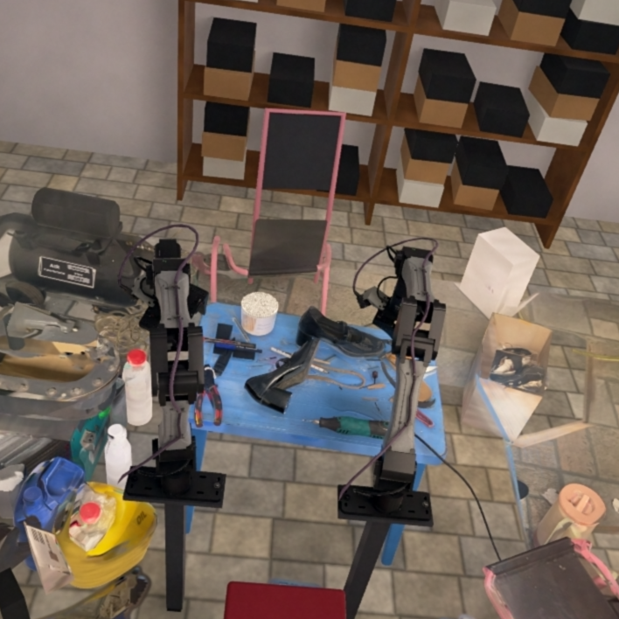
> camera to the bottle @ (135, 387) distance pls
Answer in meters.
2.16
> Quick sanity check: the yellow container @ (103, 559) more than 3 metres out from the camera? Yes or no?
no
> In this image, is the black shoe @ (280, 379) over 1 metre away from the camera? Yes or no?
yes
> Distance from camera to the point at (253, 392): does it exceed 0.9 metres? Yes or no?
yes
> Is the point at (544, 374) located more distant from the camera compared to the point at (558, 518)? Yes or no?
yes
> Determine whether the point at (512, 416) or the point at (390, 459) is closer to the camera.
point at (390, 459)
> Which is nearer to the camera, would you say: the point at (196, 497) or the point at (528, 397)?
point at (196, 497)
